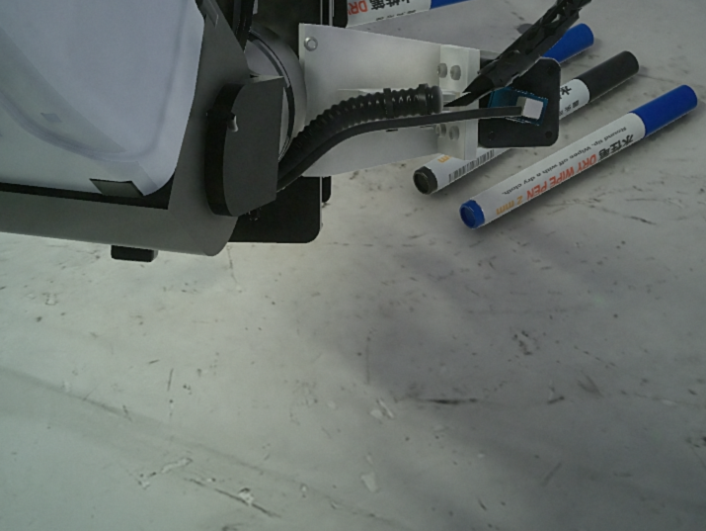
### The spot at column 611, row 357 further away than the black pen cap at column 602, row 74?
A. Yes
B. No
B.

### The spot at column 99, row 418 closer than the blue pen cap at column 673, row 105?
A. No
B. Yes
B.

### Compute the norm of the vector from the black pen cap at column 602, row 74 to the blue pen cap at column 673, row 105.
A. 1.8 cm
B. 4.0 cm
B.

